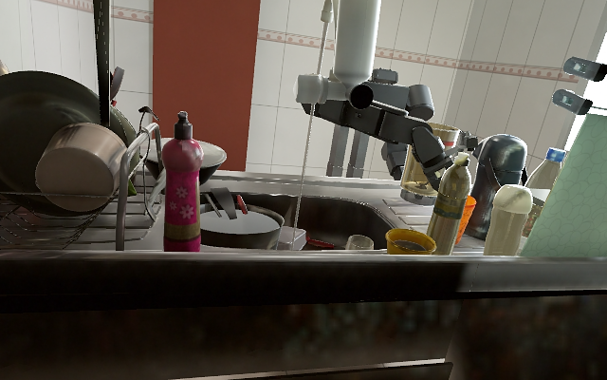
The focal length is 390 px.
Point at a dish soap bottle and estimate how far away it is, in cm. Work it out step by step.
Location: (456, 183)
Opposite edges: (435, 200), (463, 208)
Apparent size = √((463 − 435)² + (208 − 200)²) = 29 px
True size ≈ 5.7 cm
Depth = focal length × true size ÷ apparent size = 390 × 5.7 ÷ 29 = 76.7 cm
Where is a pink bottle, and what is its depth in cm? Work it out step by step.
Location: (183, 213)
Opposite edges: (165, 195), (198, 195)
Apparent size = 198 − 165 = 33 px
True size ≈ 5.5 cm
Depth = focal length × true size ÷ apparent size = 390 × 5.5 ÷ 33 = 65.0 cm
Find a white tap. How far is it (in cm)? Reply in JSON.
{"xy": [363, 33], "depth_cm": 57.5}
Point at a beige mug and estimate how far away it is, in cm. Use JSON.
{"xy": [74, 148], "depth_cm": 59.8}
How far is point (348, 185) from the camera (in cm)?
130.0
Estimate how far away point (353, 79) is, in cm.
59.9
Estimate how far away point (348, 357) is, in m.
1.590
